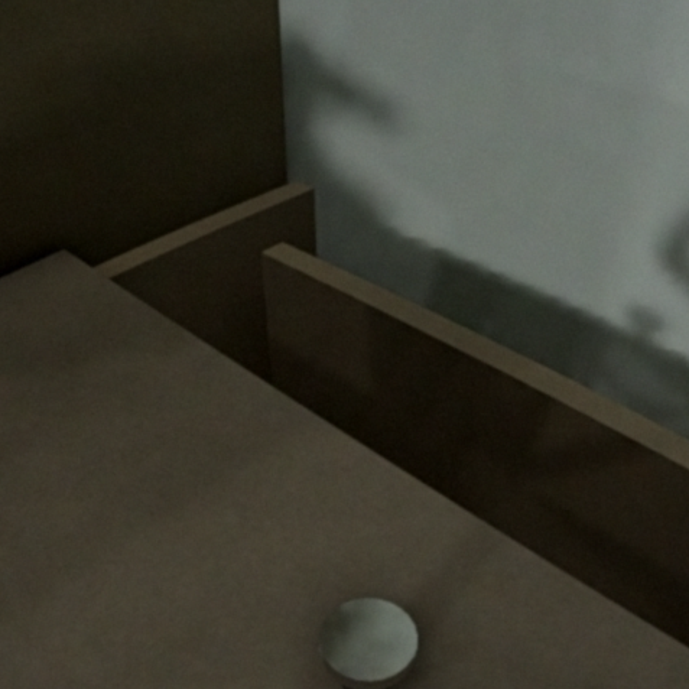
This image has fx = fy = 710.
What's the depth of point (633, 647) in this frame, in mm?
164mm
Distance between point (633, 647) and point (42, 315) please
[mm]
266mm
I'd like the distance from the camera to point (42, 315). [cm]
29.6cm
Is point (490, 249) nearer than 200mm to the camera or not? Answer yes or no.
no
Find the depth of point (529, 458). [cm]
35.0cm
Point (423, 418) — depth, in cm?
39.6cm
